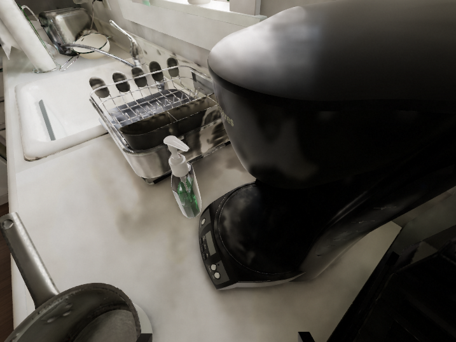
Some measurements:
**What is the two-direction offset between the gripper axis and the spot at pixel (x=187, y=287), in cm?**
left 6.7 cm, down 6.4 cm

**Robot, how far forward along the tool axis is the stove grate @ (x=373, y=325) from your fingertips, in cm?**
12.4 cm

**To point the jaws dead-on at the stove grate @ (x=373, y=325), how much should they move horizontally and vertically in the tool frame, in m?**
right 0.193 m, down 0.083 m

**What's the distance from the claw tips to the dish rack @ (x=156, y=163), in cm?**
30.8 cm

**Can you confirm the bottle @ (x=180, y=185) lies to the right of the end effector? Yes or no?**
no

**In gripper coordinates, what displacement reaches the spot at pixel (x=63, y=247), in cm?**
left 31.3 cm, down 1.3 cm, forward 22.4 cm

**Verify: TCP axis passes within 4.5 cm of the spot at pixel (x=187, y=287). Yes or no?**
no

